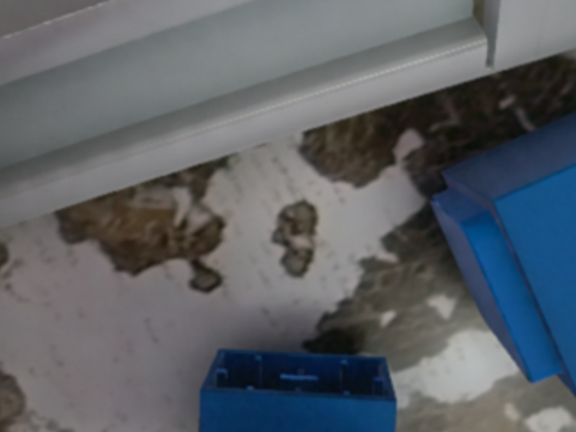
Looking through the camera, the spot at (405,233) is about 104 millimeters away.
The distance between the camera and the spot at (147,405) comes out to 115 millimeters.
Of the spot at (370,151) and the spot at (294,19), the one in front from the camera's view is the spot at (294,19).
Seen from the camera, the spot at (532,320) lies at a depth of 76 millimeters.
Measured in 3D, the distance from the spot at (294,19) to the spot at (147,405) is 88 millimeters.
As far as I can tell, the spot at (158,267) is 109 millimeters from the camera.
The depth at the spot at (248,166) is 103 millimeters.
